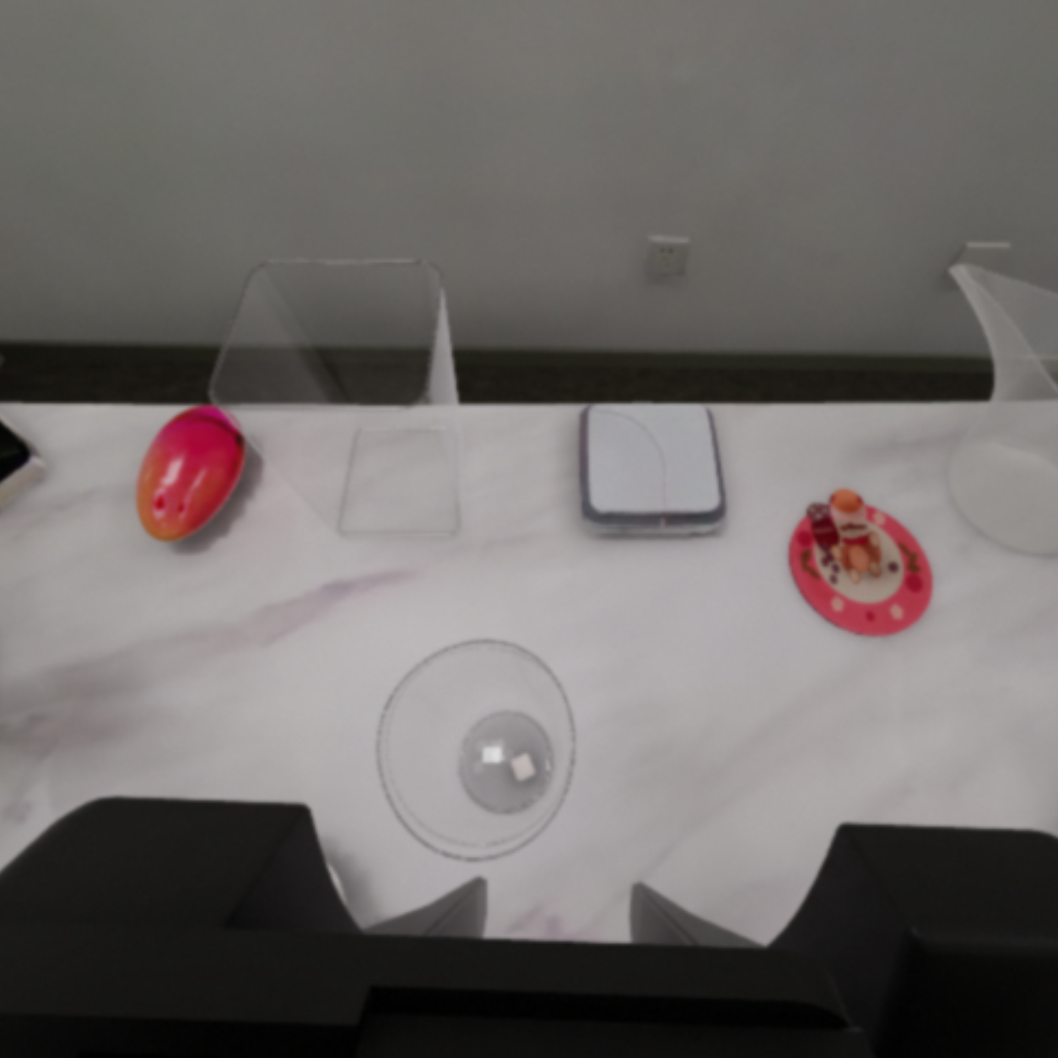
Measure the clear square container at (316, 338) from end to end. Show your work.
Real span ≈ 19.2 cm
Edge pixels: (336, 260), (336, 537)
Span in pixels = 537 - 260 = 277 px
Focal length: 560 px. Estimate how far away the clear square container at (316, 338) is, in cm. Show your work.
Depth = focal length * real span / span in pixels = 560 * 19.2 / 277 = 38.8 cm
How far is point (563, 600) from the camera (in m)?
0.43
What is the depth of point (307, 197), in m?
1.07
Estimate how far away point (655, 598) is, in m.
0.43
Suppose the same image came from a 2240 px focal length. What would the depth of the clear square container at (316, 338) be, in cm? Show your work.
Depth = focal length * real span / span in pixels = 2240 * 19.2 / 277 = 155.3 cm
